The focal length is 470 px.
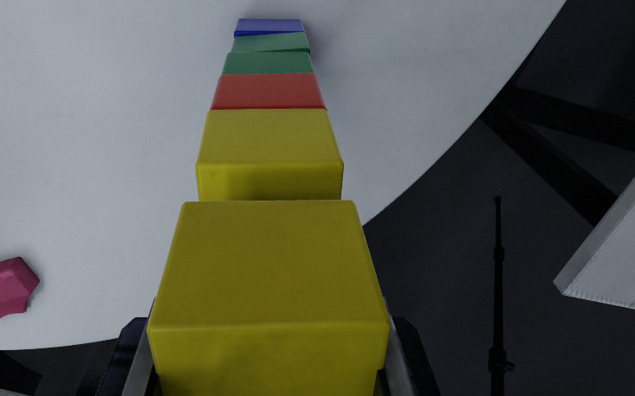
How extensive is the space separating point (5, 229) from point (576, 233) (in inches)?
58.15

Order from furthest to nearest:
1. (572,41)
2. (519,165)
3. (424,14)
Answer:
1. (519,165)
2. (572,41)
3. (424,14)

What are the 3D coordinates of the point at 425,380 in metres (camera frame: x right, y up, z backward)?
(0.024, -0.040, -0.103)

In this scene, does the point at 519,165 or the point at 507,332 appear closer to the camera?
the point at 519,165

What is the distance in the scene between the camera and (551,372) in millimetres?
1779

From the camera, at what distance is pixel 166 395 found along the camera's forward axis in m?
0.098

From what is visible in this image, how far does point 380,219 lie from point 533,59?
56.9cm

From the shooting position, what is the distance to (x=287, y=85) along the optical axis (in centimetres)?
22.1

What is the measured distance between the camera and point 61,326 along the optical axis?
1.665 ft

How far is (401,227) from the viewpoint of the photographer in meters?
1.384

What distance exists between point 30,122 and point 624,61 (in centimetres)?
104.4

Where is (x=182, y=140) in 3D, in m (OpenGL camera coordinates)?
(-0.121, 0.051, -0.410)

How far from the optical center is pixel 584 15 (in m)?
0.928

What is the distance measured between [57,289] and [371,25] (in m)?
0.411

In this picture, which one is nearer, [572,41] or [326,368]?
[326,368]

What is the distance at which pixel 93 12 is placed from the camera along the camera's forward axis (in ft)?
1.154

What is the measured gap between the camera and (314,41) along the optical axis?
38.1 centimetres
